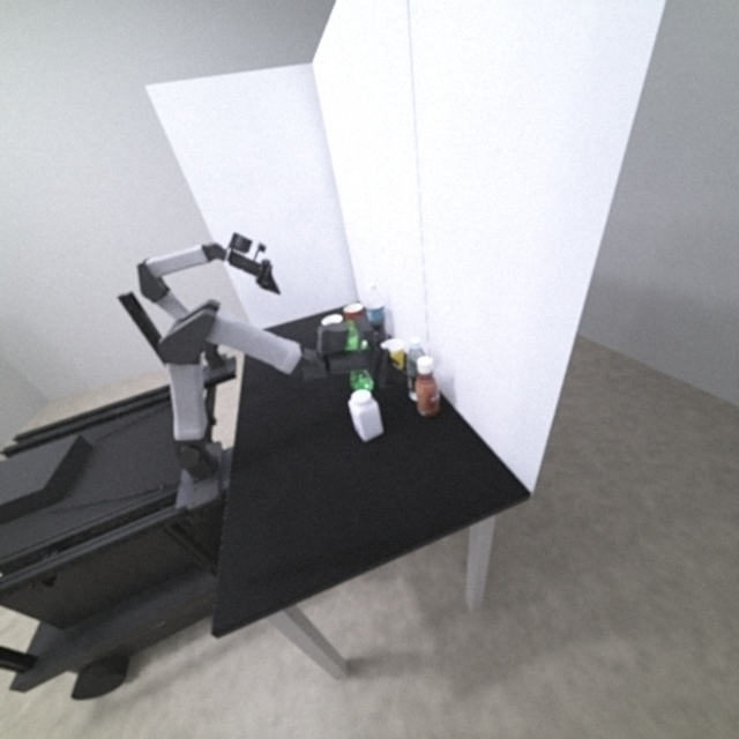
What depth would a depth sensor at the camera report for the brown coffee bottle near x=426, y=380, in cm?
70.8 centimetres
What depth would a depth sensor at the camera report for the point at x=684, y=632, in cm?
88.0 centimetres
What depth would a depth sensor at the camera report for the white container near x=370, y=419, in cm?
70.9 centimetres
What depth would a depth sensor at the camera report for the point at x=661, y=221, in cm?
155.6 centimetres
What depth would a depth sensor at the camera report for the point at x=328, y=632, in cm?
102.3 centimetres
